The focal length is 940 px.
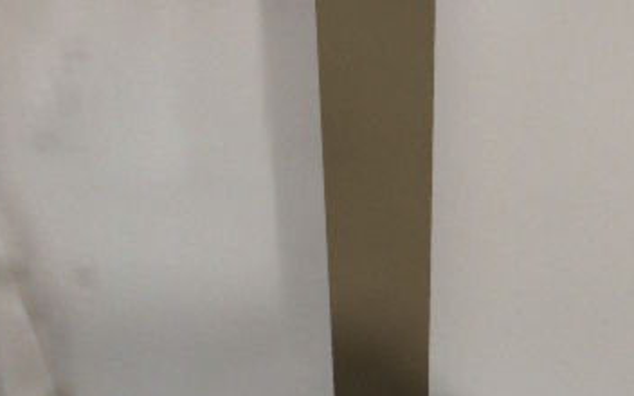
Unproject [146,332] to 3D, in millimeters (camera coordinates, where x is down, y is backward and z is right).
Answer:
(17, -122, -21)

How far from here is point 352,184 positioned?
96mm

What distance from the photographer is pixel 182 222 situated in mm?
112

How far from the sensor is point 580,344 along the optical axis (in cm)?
11.8

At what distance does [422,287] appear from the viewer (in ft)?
0.33

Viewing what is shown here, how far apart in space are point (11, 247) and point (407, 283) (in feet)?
0.16

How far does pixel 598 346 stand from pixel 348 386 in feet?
0.11

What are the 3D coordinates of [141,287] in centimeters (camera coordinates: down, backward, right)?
(1.1, -11.8, -2.1)

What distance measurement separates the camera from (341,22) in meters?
0.09

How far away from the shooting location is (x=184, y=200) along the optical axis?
110mm

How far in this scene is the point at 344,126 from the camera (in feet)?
0.30

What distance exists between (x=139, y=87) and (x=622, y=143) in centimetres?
5.3

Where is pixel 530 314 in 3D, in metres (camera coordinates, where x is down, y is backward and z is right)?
(0.014, -0.116, 0.027)

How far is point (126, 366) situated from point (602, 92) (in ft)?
0.23

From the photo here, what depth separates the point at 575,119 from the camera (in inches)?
3.96

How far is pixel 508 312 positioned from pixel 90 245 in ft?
0.17

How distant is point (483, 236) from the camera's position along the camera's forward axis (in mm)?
110

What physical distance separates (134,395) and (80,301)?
16mm
